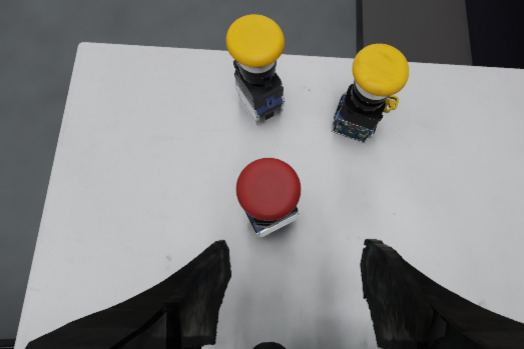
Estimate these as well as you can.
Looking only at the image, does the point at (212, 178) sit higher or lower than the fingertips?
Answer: Higher.
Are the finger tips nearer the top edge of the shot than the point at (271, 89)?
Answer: No.
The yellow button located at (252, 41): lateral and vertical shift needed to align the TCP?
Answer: Left 0.030 m, up 0.087 m.
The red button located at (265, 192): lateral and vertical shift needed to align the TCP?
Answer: Left 0.019 m, up 0.009 m.
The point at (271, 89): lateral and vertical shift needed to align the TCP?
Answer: Left 0.022 m, up 0.059 m.
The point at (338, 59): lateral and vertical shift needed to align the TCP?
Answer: Right 0.035 m, up 0.082 m.
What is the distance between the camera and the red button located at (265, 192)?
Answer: 0.155 m.
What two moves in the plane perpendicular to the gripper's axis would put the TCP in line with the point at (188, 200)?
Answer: Left 0.090 m, down 0.024 m.
